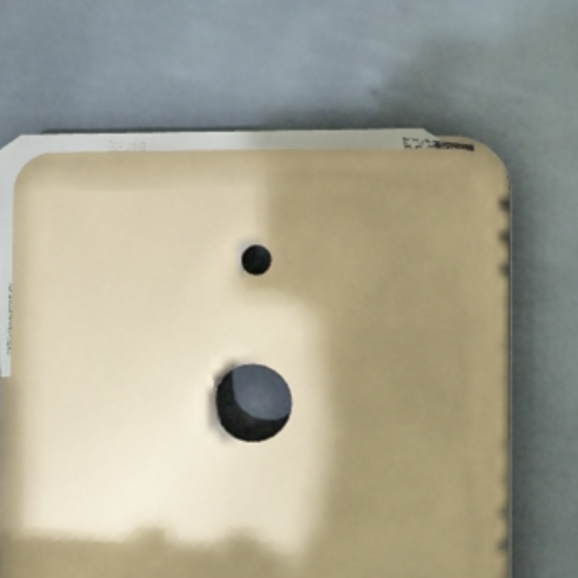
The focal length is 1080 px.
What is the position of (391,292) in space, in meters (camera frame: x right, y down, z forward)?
(0.014, 0.000, 0.148)

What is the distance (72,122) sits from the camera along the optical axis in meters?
0.158

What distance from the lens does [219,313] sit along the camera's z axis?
0.148m

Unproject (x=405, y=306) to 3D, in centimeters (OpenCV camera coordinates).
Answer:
(1.6, 0.2, 14.8)

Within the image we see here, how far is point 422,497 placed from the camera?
147 mm

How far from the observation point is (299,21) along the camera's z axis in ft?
0.520

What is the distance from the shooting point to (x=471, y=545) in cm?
14.7

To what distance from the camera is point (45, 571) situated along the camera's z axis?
0.147 meters

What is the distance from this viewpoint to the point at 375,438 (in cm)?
14.7

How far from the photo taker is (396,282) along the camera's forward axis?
14.8 cm

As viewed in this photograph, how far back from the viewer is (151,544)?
0.147 metres

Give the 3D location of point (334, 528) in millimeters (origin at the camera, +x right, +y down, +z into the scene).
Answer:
(6, 33, 147)
